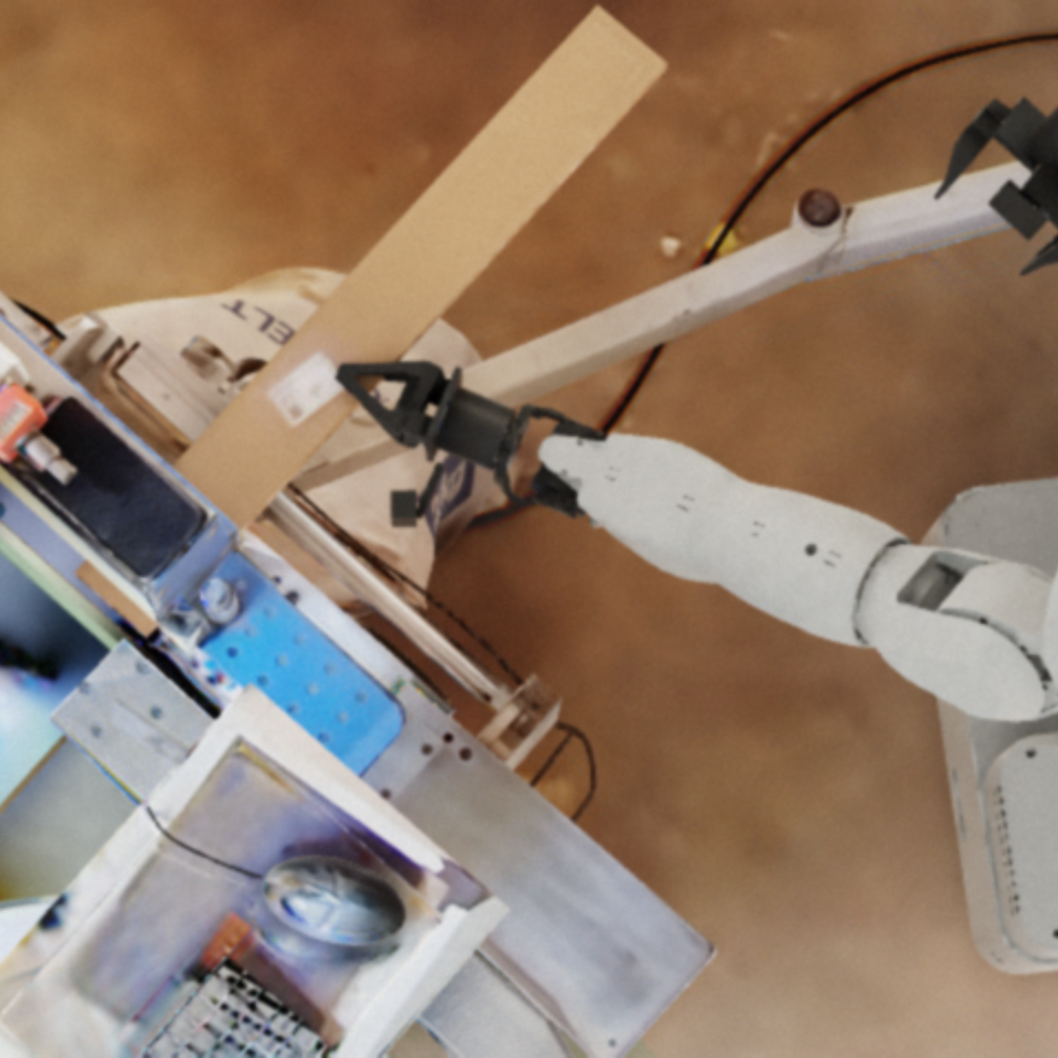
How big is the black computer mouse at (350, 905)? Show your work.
True size ≈ 11.0 cm
Edge pixels: (264, 877), (403, 923)
Apparent size = sqrt((403 - 264)^2 + (923 - 877)^2) = 146 px
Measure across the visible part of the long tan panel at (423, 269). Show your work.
True size ≈ 8.4 cm
Edge pixels: (385, 235), (456, 299)
Apparent size = sqrt((456 - 385)^2 + (299 - 235)^2) = 96 px
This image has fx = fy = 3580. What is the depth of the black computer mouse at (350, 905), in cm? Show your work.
Distance from the camera = focal length * true size / apparent size = 3580 * 11.0 / 146 = 269.7 cm
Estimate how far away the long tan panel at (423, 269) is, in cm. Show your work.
Distance from the camera = focal length * true size / apparent size = 3580 * 8.4 / 96 = 313.2 cm
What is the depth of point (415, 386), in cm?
306.0
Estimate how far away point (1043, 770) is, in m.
3.557
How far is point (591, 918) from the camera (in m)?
3.012
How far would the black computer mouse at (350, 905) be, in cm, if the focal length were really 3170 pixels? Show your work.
Distance from the camera = focal length * true size / apparent size = 3170 * 11.0 / 146 = 238.8 cm
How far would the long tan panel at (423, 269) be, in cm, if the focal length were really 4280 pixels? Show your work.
Distance from the camera = focal length * true size / apparent size = 4280 * 8.4 / 96 = 374.5 cm
